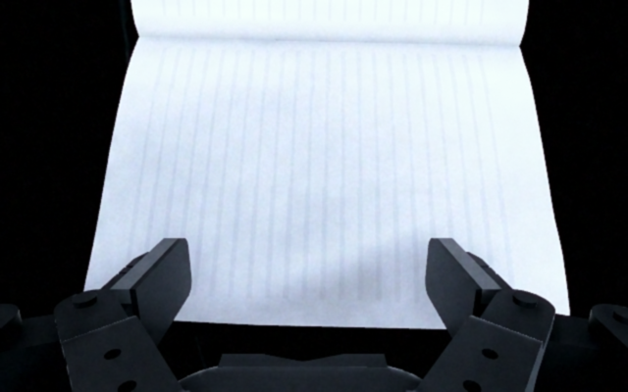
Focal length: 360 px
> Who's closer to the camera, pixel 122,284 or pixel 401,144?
pixel 122,284
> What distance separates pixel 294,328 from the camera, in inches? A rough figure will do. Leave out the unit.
6
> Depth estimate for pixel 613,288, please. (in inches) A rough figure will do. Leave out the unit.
7
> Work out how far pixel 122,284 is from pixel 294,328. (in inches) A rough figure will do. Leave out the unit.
4
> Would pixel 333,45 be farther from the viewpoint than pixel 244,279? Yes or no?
yes
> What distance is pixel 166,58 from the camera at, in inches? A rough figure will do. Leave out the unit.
7
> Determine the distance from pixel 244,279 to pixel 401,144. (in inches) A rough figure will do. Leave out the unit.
4
